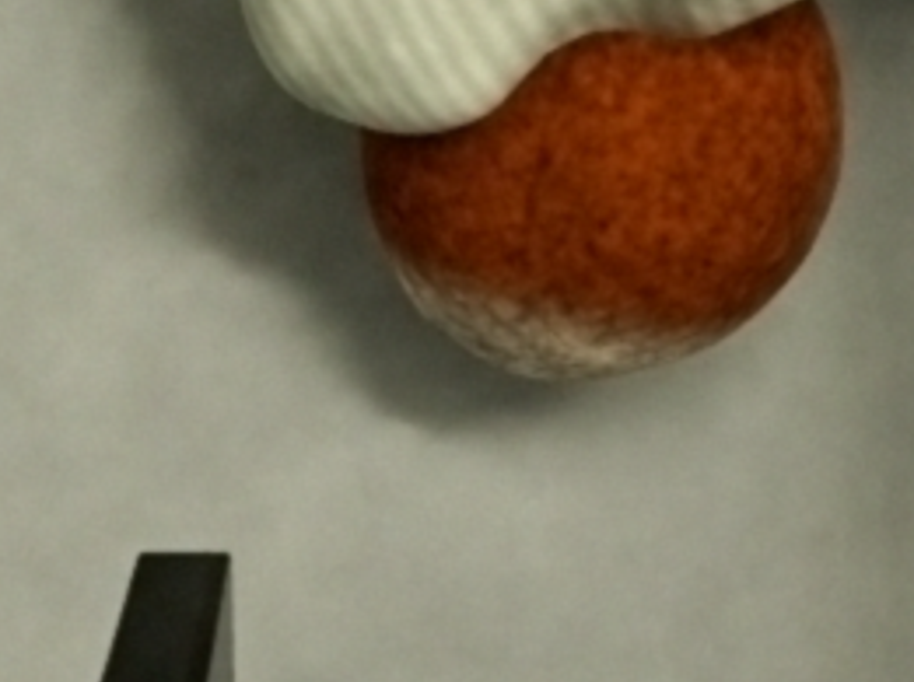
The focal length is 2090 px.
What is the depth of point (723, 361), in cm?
35.3
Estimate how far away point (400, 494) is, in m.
0.354
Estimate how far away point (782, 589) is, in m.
0.357
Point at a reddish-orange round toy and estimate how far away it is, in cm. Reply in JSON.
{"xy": [642, 232], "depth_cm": 28.3}
